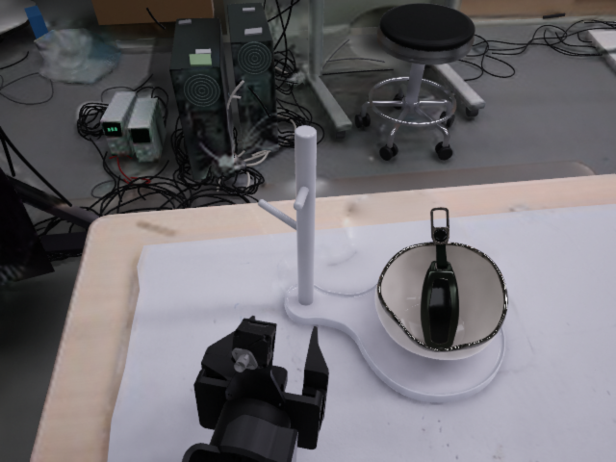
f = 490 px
Q: From the camera, how far is the dark car key fob near column 442, row 301?
A: 53.8 centimeters.
Q: From the camera, how far is the stool near column 411, row 25?
A: 164.2 centimeters.
Q: From the camera, how far is the power supply near column 141, row 127?
A: 186.3 centimeters.
Q: From the camera, how far is the white stand near column 386, row 359?
A: 54.9 centimeters.
Q: From the camera, how far is the computer near column 216, row 140?
A: 179.1 centimeters.
Q: From the camera, how far is pixel column 427, row 320?
A: 54.2 centimeters.
Q: So how far away from us is pixel column 305, row 312 in this picture?
A: 59.2 centimeters.
Q: How much distance separates the camera from pixel column 402, row 261?
A: 57.2 centimeters.
